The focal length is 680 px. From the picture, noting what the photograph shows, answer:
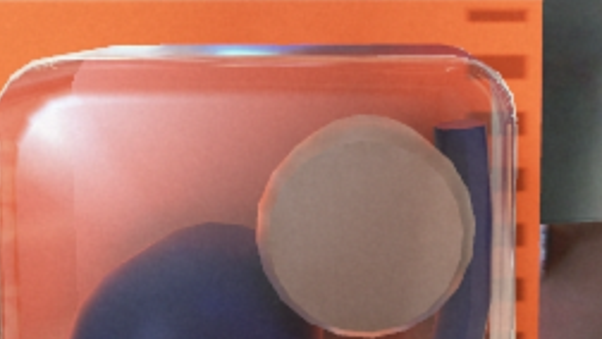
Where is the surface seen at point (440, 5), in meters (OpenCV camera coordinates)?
(0.022, -0.026, 0.103)

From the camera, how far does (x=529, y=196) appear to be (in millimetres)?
107

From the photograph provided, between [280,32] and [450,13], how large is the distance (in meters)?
0.027

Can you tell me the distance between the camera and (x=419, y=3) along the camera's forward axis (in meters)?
0.104

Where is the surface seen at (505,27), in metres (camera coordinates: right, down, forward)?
(0.032, -0.022, 0.103)

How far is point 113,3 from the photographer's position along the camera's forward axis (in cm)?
10.8

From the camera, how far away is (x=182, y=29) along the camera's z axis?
108 millimetres

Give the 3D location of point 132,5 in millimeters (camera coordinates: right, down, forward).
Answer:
(-26, -26, 108)

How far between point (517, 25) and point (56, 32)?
0.072m

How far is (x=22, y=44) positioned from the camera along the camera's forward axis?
0.111m

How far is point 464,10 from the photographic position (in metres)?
0.103

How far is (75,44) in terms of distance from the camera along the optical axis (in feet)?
0.360

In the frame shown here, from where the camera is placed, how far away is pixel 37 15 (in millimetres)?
110

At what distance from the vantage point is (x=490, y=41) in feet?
0.339

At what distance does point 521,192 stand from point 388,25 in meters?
0.034
